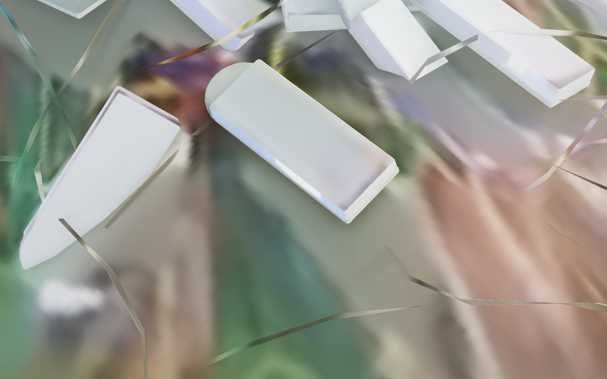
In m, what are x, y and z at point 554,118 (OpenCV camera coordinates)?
(0.070, -0.020, 0.413)

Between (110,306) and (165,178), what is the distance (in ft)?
0.123

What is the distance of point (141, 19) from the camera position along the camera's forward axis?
1.421 feet

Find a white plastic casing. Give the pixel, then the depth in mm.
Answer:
[266, 122], 391 mm

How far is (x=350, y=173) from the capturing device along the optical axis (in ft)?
1.245

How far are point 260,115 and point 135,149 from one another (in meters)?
0.036

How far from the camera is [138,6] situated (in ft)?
1.431

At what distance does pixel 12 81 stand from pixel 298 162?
4.24 inches

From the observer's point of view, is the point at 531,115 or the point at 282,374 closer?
the point at 282,374

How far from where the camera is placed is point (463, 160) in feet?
1.282

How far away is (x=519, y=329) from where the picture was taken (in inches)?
14.56

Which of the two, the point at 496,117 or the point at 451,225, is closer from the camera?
the point at 451,225

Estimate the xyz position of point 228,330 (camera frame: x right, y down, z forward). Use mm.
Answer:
(-19, 36, 377)

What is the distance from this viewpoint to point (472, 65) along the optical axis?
0.423 meters

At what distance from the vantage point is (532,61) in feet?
1.343

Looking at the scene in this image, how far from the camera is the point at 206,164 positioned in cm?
39.5

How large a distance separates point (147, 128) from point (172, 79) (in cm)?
2.4
